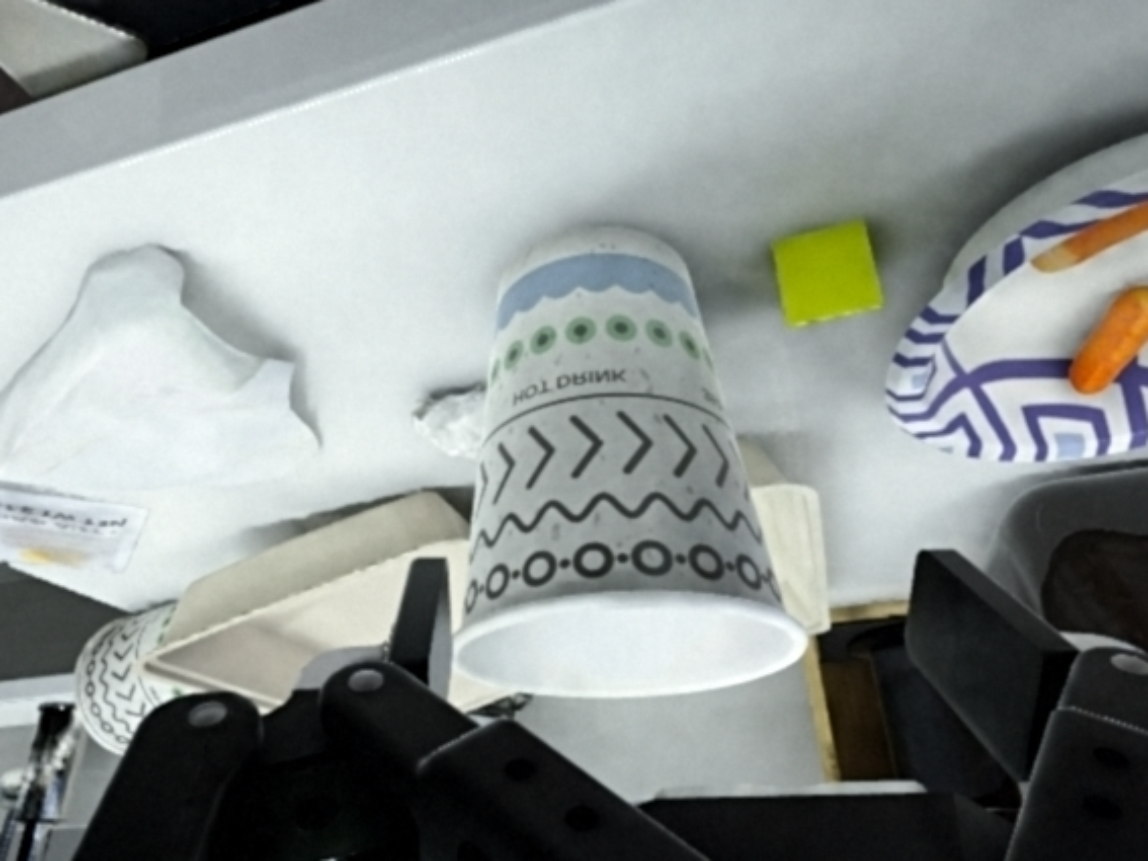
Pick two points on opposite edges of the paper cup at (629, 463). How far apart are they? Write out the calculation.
True size ≈ 13.5 cm
Edges: (629, 228), (629, 696)
Size in pixels = 696 - 228 = 468 px
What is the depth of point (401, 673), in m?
0.108
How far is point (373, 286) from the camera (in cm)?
26.1
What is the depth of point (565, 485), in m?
0.191
